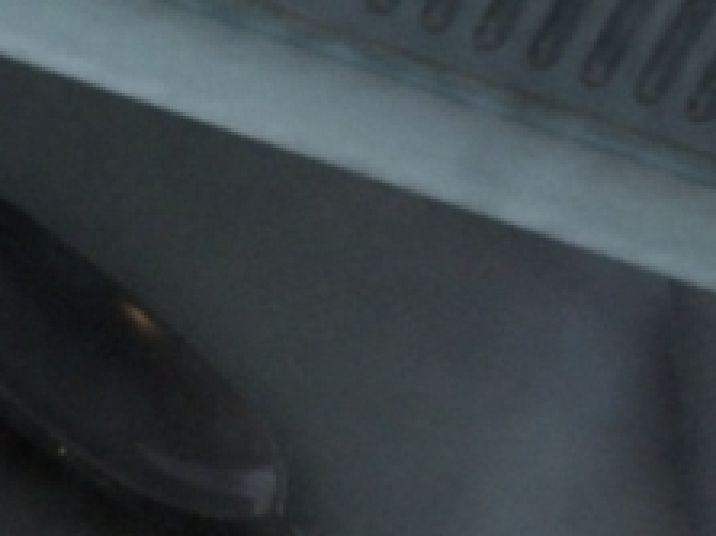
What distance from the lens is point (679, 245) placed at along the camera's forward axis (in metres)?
0.695

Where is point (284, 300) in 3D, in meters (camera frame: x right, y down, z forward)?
(-0.011, 0.005, 0.975)

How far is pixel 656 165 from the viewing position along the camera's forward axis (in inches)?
26.88

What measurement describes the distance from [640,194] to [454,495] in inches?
10.60

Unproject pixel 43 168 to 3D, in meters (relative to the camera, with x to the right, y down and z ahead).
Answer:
(-0.046, -0.015, 0.974)

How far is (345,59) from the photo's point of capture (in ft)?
2.209

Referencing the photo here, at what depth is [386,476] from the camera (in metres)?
0.954

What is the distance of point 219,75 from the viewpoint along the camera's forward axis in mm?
680

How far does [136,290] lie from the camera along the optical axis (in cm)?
96.2

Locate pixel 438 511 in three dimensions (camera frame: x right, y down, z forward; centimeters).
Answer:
(1.1, 3.5, 95.3)

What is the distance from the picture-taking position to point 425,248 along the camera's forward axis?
1.000 m

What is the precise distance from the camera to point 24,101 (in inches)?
38.77

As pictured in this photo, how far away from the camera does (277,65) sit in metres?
0.679
